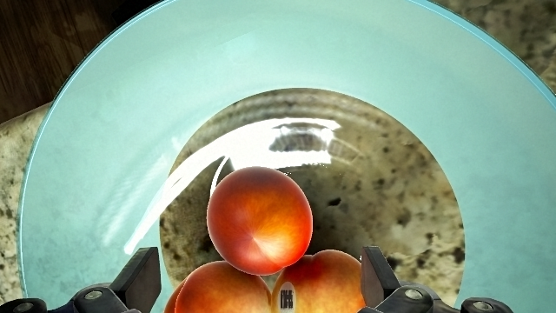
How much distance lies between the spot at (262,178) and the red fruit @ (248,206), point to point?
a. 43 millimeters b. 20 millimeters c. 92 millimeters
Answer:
b. 20 millimeters
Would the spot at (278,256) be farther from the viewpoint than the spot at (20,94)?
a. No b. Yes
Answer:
a. No
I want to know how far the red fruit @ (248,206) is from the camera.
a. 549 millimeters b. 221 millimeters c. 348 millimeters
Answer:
b. 221 millimeters
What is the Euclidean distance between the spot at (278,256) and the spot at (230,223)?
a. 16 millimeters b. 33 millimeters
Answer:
b. 33 millimeters
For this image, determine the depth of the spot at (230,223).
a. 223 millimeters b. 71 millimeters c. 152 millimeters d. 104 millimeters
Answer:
a. 223 millimeters
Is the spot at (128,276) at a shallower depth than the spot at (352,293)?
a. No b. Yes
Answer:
b. Yes
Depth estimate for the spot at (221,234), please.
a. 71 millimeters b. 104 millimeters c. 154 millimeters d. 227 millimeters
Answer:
d. 227 millimeters
